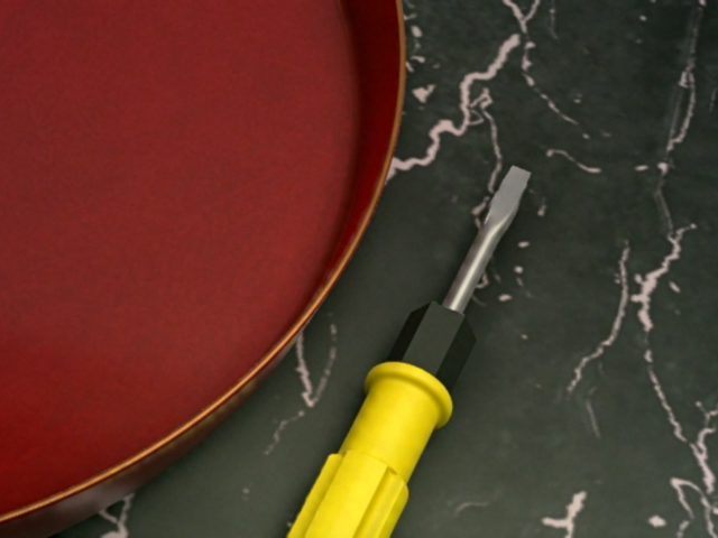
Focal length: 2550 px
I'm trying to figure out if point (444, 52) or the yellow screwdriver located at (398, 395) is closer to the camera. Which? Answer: the yellow screwdriver located at (398, 395)
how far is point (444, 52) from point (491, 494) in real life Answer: 12.9cm
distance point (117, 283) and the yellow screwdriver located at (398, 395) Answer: 7.2cm
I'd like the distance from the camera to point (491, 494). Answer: 56.0cm
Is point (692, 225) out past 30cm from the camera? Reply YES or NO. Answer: YES
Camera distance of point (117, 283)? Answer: 57.5cm
